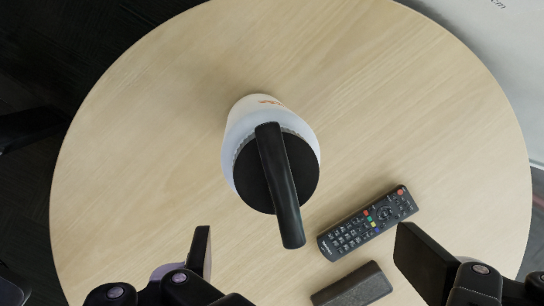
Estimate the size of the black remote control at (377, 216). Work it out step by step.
Actual size: about 15.8 cm
Edges: (320, 251), (411, 196)
Size in the image = sqrt((411 - 320)^2 + (251 - 196)^2) = 106 px
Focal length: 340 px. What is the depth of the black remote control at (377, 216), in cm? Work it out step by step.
Distance from the camera = focal length * actual size / size in the image = 340 * 15.8 / 106 = 50.7 cm
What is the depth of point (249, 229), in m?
0.535
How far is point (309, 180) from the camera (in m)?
0.265
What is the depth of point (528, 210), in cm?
54.3
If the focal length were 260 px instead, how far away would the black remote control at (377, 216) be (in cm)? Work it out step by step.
Distance from the camera = focal length * actual size / size in the image = 260 * 15.8 / 106 = 38.8 cm
